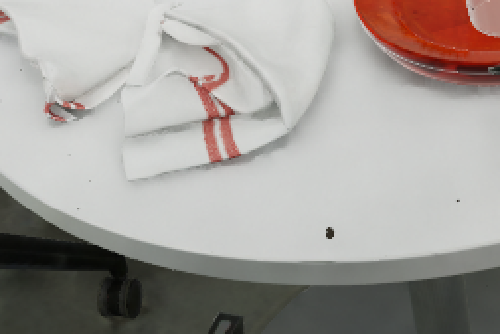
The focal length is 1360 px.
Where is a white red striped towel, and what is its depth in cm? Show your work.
Location: (194, 58)
Edges: (121, 98), (331, 48)
Size in the image = √((331 − 121)² + (98 − 48)²) = 216 px
True size ≈ 19.1 cm
Depth = focal length × true size / size in the image = 1360 × 19.1 / 216 = 120.3 cm
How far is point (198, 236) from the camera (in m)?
1.044
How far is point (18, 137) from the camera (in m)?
1.184
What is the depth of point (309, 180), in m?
1.079
